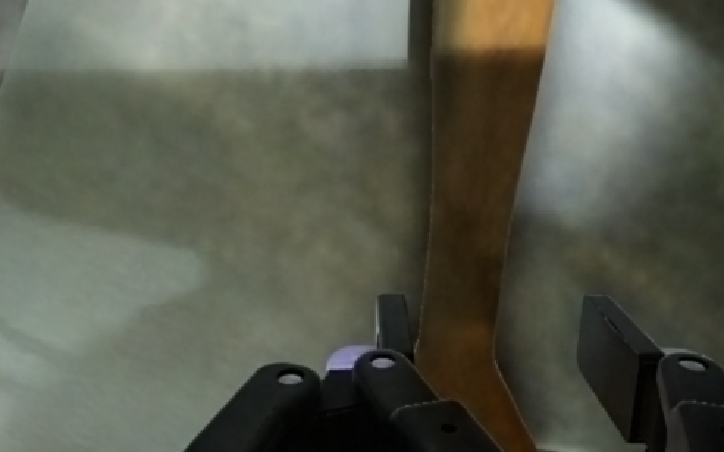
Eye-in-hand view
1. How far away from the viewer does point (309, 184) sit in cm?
18.6
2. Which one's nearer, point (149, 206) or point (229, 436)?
point (229, 436)
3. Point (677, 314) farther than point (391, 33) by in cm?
3.0
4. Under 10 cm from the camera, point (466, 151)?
no
